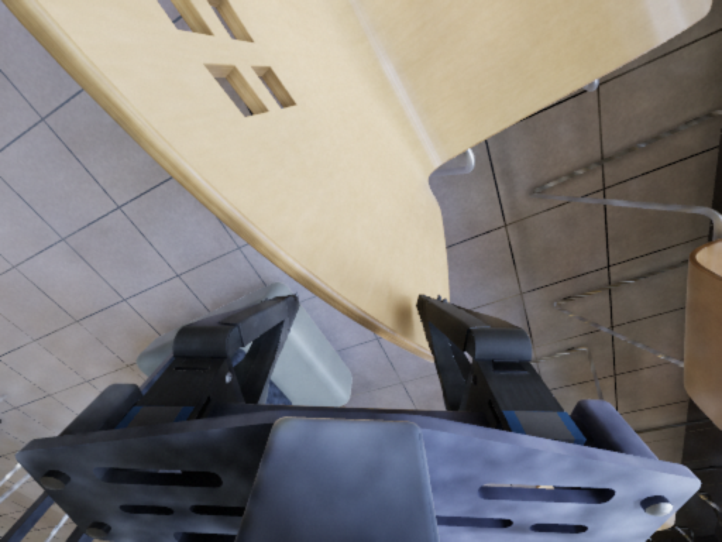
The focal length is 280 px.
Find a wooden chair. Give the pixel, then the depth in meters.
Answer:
(707,271), 0.480 meters

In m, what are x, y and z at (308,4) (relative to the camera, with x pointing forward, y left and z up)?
(0.276, 0.052, 0.259)

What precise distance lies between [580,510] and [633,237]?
1.261m

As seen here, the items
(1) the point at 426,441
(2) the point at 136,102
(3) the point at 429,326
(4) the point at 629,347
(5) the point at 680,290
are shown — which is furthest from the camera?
(4) the point at 629,347

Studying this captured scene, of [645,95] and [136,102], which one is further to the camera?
[645,95]

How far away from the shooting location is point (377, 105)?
366mm

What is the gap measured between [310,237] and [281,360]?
39.34 inches

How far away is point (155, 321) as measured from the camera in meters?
1.240

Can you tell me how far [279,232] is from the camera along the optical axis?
0.383 feet

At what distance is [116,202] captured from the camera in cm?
98.4

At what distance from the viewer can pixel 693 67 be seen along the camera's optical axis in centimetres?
73.2

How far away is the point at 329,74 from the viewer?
257mm

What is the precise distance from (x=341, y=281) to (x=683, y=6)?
56.4 centimetres

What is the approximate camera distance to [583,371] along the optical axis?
4.155ft

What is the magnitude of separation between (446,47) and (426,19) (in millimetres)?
43

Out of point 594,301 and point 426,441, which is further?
point 594,301

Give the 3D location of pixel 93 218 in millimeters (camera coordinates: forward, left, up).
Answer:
(1017, 960, 190)

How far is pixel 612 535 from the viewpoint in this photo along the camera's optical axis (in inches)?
2.74
